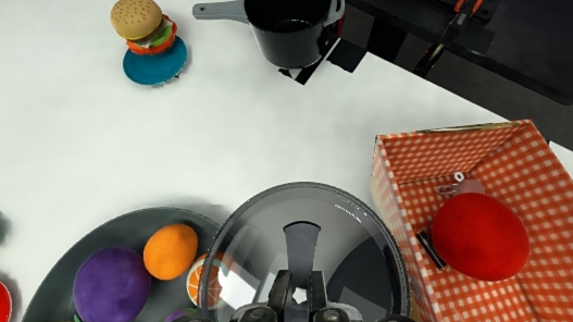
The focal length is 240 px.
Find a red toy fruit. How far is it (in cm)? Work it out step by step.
Location: (468, 227)
Edge pixels: (463, 273), (500, 201)
Size in the image = √((500 - 463)² + (273 - 201)²) = 81 px
Actual size ≈ 7.3 cm
Depth = focal length × actual size / size in the image = 240 × 7.3 / 81 = 21.6 cm
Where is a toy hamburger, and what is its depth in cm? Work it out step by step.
Location: (136, 11)
Edge pixels: (126, 42), (160, 7)
Size in the image = √((160 - 126)² + (42 - 7)²) = 49 px
Actual size ≈ 7.3 cm
Depth = focal length × actual size / size in the image = 240 × 7.3 / 49 = 35.8 cm
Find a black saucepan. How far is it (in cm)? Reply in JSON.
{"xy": [284, 38], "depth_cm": 30.4}
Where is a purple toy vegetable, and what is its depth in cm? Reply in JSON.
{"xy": [111, 292], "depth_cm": 23.3}
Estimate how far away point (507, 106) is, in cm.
120.5
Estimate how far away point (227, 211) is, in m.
0.319
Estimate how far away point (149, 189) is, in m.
0.329
